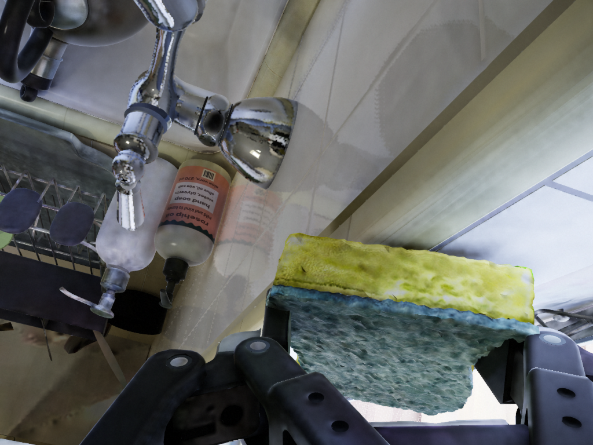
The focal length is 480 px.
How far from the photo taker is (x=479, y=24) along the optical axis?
11.6 cm

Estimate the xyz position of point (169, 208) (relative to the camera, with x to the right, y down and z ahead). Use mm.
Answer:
(-150, -17, 565)

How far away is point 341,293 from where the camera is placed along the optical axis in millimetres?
131

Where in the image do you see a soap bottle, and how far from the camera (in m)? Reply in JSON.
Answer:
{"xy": [200, 203], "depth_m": 0.565}

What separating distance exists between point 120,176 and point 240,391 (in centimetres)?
21.2

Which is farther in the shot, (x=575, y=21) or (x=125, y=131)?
(x=125, y=131)

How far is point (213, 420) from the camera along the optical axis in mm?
112

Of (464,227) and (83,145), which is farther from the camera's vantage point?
(83,145)

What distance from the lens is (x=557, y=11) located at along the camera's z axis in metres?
0.094

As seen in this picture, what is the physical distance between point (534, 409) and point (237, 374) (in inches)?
2.53

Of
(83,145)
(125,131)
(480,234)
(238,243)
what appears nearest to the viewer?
(480,234)

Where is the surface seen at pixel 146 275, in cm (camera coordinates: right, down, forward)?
(-31.4, 11.1, 100.2)

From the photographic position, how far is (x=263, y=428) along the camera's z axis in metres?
0.117

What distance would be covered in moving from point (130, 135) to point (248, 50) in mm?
265

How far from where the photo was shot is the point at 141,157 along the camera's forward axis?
0.969 feet

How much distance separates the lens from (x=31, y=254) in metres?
1.009

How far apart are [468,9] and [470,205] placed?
2.03 inches

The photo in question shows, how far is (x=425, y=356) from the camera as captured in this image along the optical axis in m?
0.151

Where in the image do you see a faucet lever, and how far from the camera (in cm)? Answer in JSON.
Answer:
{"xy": [128, 192], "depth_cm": 30.5}

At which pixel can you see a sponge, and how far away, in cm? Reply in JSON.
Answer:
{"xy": [373, 348], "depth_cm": 15.6}
